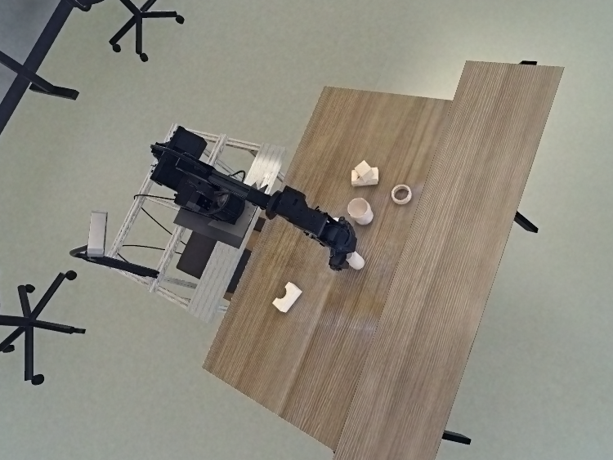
Of pixel [540, 86] and the light wooden arch block located at [288, 299], the camera is farther from the light wooden arch block located at [288, 299].
The light wooden arch block located at [288, 299] and pixel [383, 112] are 51.2 cm apart.
Pixel [383, 112] has a depth from the camera of 91.3 cm.
The z-distance from the camera to the light wooden egg cup located at [355, 207] is 82.5 cm.
The distance between the lens and pixel [408, 261] is 64.6 cm.
Looking at pixel [397, 421] and pixel [354, 329], the one further back is pixel [354, 329].
Pixel [440, 389] has a depth from the camera of 56.8 cm.
The camera sees pixel [354, 444] at a depth of 59.1 cm.
